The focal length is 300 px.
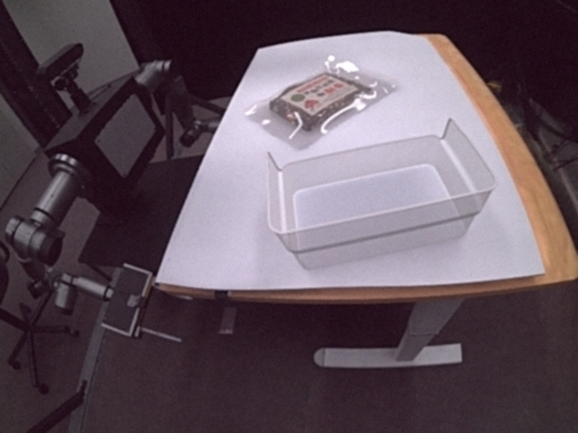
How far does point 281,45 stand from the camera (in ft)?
2.66

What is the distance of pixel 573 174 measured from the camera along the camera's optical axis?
0.98m

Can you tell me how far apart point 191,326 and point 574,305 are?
143.6 centimetres

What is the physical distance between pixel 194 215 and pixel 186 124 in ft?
2.79

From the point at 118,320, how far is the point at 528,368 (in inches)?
45.64

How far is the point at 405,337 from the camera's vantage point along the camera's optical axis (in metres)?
0.57

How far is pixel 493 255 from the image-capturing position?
0.945ft

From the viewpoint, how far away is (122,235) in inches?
37.32

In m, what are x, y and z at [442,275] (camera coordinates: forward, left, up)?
(0.294, -0.169, -0.065)

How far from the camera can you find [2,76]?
0.48m

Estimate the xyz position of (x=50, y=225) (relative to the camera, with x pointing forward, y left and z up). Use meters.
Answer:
(0.532, 0.547, -0.022)

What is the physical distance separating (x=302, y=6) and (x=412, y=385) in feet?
6.49

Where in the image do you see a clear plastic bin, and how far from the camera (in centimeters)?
(413, 197), 36.5 centimeters

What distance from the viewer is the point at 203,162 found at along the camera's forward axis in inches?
20.49

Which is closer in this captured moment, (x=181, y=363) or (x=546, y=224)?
(x=546, y=224)

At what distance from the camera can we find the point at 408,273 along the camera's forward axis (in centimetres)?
30.7

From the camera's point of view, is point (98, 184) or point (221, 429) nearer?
point (98, 184)

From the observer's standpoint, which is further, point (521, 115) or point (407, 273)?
point (521, 115)
